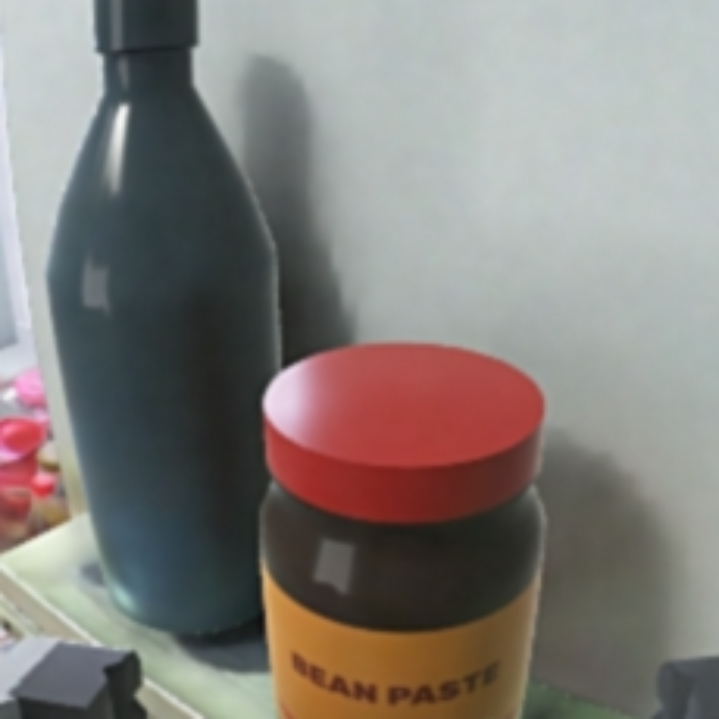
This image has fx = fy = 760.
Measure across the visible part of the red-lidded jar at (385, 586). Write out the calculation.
Physical span: about 5.9 cm
Opposite edges: (263, 586), (540, 586)
Apparent span = 540 - 263 = 277 px
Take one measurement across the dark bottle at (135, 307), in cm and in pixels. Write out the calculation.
Physical span: about 6.5 cm
Opposite edges: (50, 311), (277, 301)
Apparent span = sqrt((277 - 50)^2 + (311 - 301)^2) = 227 px
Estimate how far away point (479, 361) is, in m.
0.17
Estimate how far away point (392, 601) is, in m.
0.14
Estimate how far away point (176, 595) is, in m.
0.22
